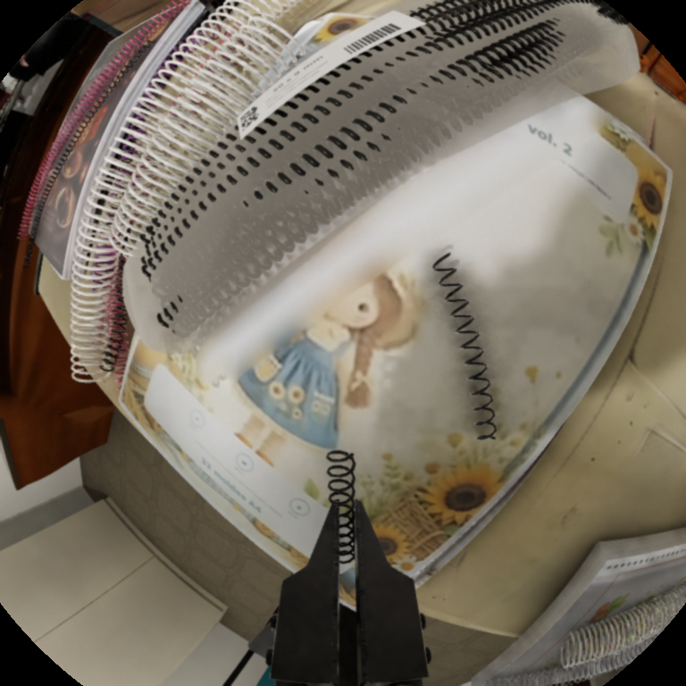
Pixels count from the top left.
distance from the spot at pixel (x=518, y=65) to the black coil at (x=333, y=481) is roughly 17.5 cm
The black coil at (x=333, y=481) appears at a camera distance of 8.2 cm.
The segment joining the spot at pixel (x=608, y=177) and the spot at pixel (x=525, y=531) has a length of 18.0 cm.
Between the spot at pixel (x=525, y=531) and the spot at pixel (x=608, y=177), the one closer to the camera is the spot at pixel (x=608, y=177).
The distance from the camera to the spot at pixel (x=422, y=237) comes out to 10.5 cm.
Seen from the camera, the spot at pixel (x=76, y=161) lies at a depth of 16.3 cm.
